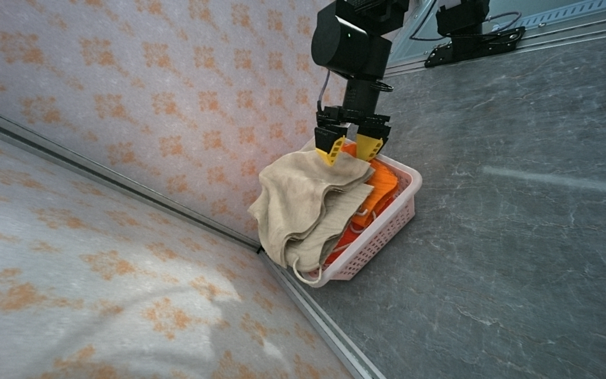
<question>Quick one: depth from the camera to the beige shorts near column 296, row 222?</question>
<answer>Roughly 40.4 cm</answer>
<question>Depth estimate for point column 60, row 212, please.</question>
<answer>Roughly 26.7 cm</answer>
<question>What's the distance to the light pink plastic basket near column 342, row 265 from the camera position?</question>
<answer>Roughly 33.5 cm</answer>
